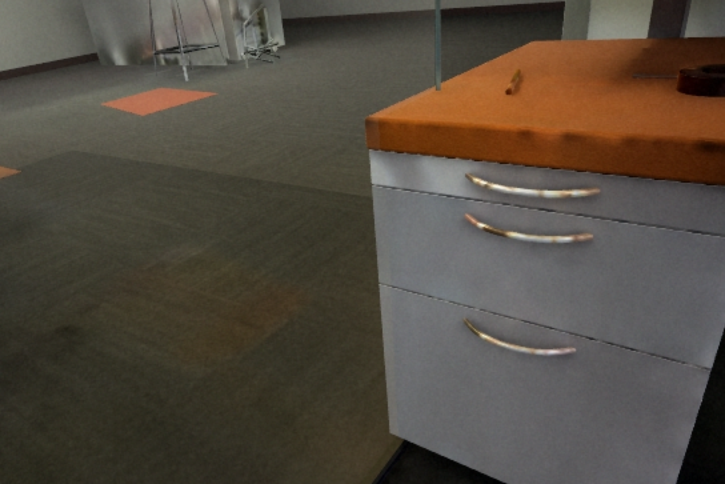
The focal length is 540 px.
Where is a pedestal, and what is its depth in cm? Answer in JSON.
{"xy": [576, 340], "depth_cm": 61.9}
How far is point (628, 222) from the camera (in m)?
0.53
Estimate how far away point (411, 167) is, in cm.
64.2
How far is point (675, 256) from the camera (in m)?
0.52
